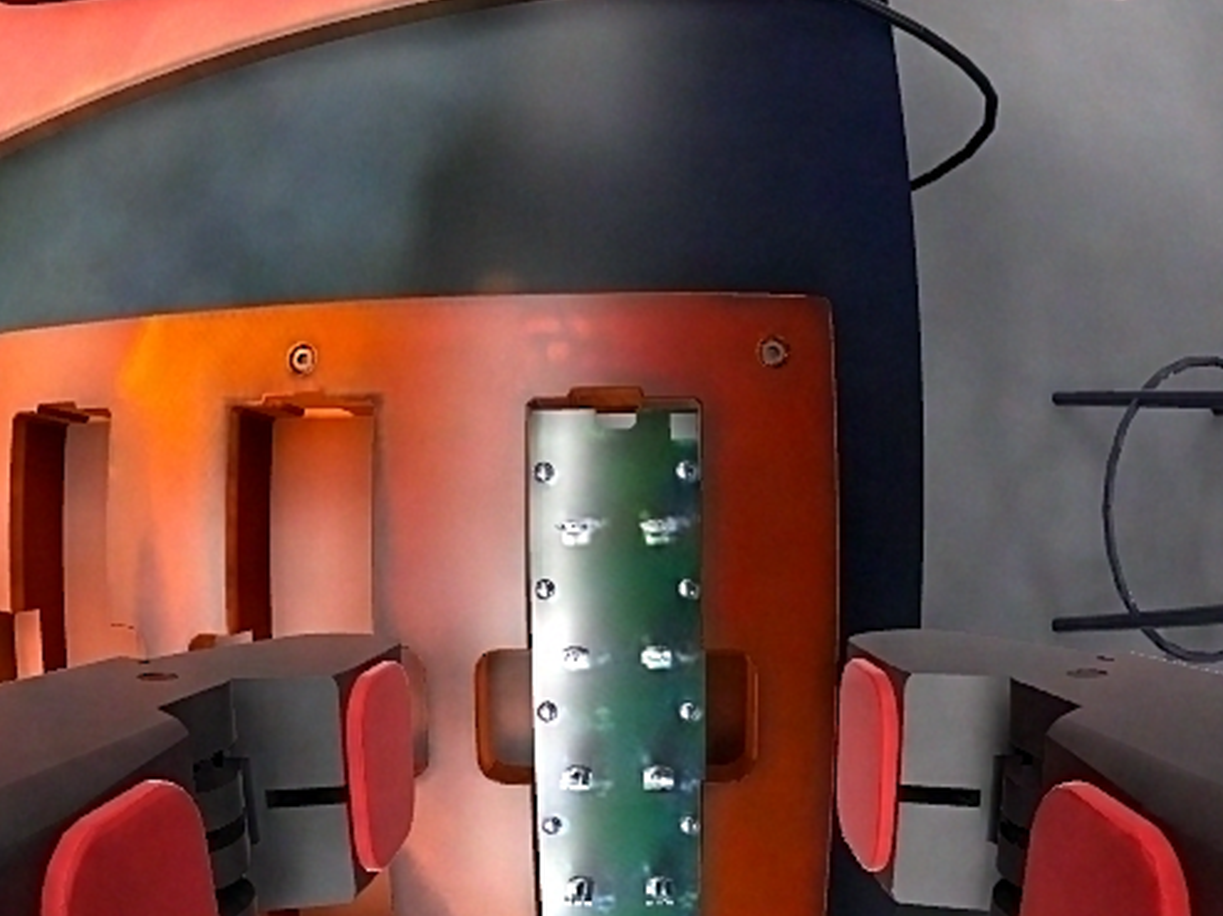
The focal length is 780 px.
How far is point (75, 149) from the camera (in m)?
0.226
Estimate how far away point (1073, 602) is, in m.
0.975
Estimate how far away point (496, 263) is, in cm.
22.4
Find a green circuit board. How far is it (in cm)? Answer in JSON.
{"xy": [617, 563], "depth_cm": 18.9}
